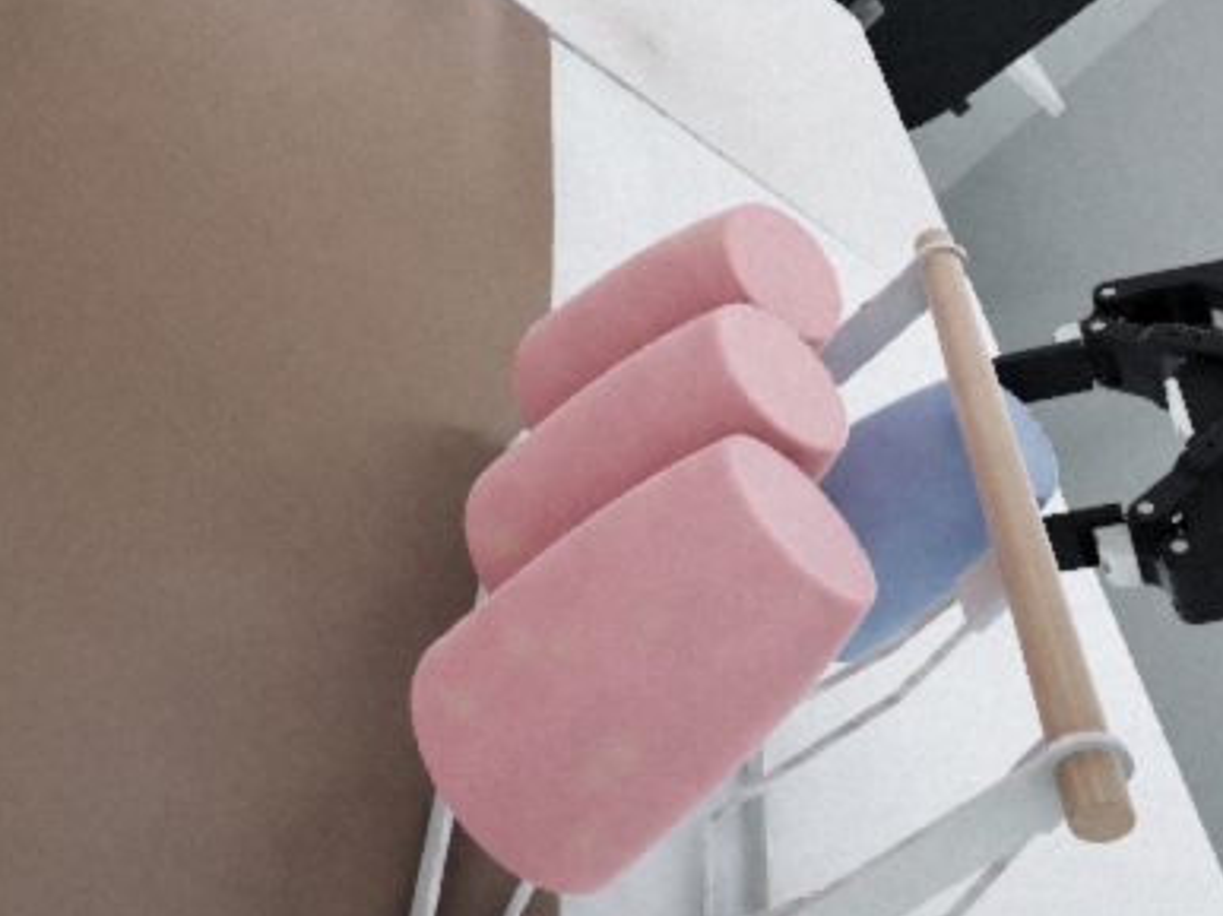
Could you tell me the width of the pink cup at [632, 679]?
approximately 70 millimeters

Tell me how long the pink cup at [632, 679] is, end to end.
approximately 120 millimeters

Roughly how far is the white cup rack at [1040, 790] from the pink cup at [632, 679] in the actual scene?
approximately 98 millimeters

